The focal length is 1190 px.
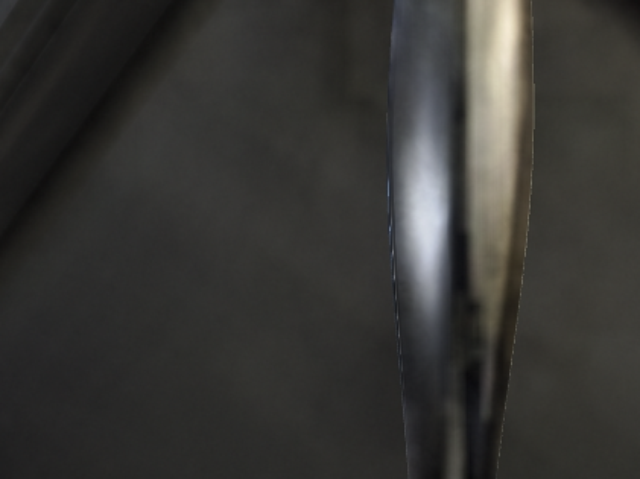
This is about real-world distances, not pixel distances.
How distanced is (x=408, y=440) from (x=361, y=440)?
0.103m

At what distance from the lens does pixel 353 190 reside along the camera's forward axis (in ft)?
0.642

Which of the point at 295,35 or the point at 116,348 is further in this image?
the point at 116,348

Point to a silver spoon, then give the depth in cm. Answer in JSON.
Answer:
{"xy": [444, 203], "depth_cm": 10.8}

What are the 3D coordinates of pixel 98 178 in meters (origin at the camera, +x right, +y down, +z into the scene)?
(-0.036, -0.010, 0.197)

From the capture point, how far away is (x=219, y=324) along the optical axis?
209 mm

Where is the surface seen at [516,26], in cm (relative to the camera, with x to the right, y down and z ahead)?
(1.7, -1.9, 10.3)

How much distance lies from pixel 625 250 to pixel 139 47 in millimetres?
86

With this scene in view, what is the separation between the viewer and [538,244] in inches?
7.83

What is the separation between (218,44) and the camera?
0.185m

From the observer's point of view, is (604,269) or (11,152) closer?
(11,152)

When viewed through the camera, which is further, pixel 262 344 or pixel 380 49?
pixel 262 344

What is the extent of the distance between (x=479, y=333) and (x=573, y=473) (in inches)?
4.68

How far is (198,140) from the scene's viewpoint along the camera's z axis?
19.3 cm

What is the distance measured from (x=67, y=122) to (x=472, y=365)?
0.287 ft

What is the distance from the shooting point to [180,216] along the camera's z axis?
0.654 feet

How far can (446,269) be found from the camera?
11.1 centimetres

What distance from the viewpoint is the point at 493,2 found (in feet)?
0.333
